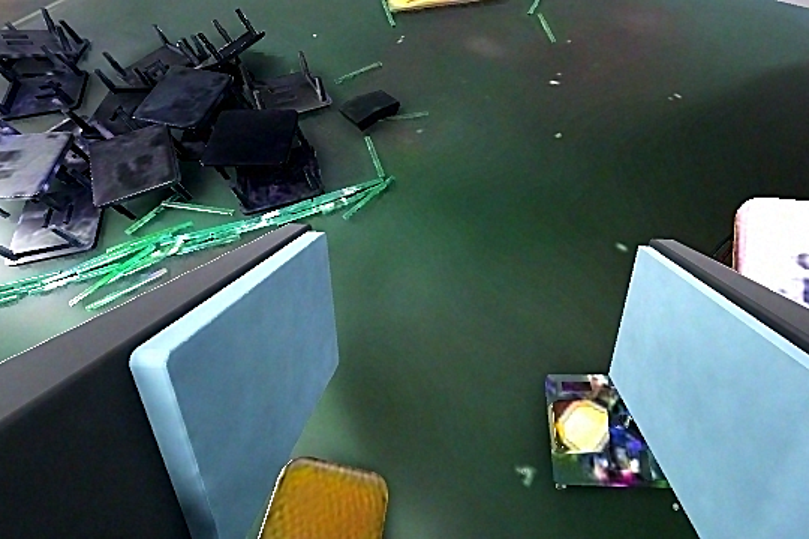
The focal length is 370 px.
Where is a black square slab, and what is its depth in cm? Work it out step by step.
Position in the image: (240, 136)
Endpoints: (206, 144), (292, 144)
Size in the image = 292 - 206 = 86 px
Actual size: about 4.5 cm
Depth = focal length * actual size / size in the image = 370 * 4.5 / 86 = 19.4 cm
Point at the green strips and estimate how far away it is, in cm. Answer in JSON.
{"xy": [110, 255], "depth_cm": 18.1}
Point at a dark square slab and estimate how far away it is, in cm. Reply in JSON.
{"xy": [289, 95], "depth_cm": 23.0}
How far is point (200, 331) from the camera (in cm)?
3.5
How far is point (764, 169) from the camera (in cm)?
21.3
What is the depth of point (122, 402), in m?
0.030
